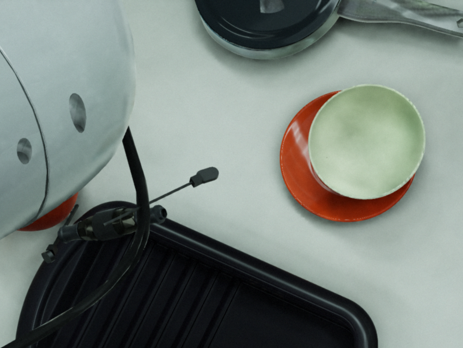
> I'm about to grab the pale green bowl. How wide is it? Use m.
0.08 m
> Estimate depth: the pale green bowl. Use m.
1.24 m
